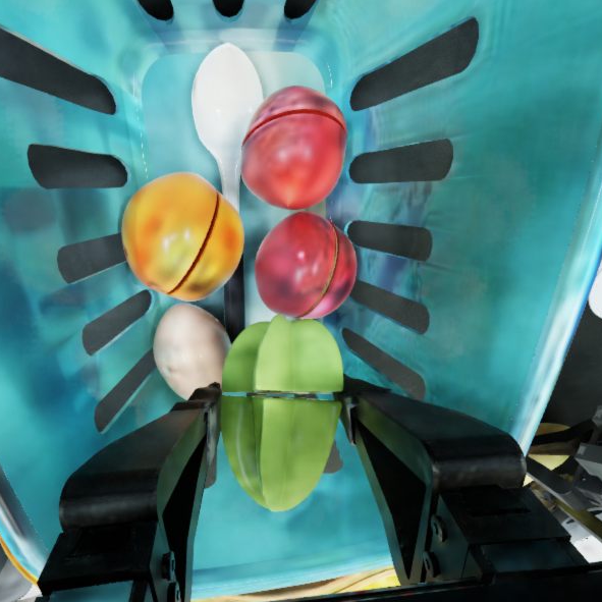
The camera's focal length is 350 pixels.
gripper axis vs the red toy fruit located at (298, 241): inside 3 cm?
a: Yes
b: No
Answer: b
Should you shift left or right to be lined up with the orange toy fruit located at (167, 255)?
a: right
b: left
Answer: b
Which vertical way does the arm shift, in its camera's picture, to aim straight at the orange toy fruit located at (167, 255)?
a: up
b: down
Answer: a
What's the forward offset of the orange toy fruit located at (167, 255) from the fingertips along the tool axis?
a: 10.2 cm
b: 2.2 cm
c: 4.7 cm
d: 22.2 cm
Answer: b
